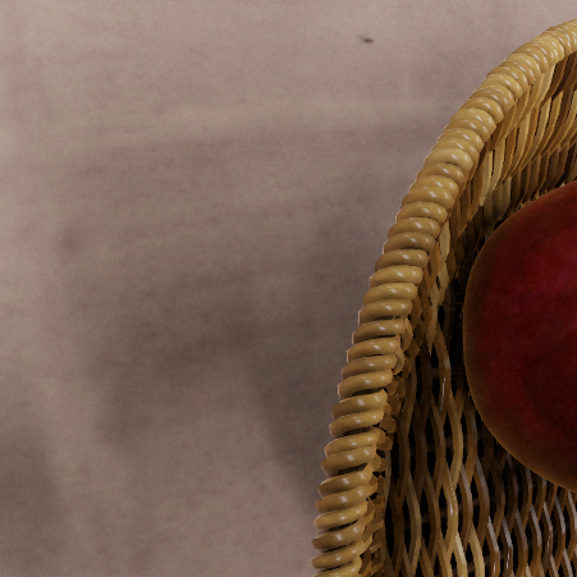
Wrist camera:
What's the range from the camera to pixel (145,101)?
About 21.4 centimetres
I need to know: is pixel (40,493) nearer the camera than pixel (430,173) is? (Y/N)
N
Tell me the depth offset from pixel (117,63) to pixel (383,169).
About 4.2 centimetres
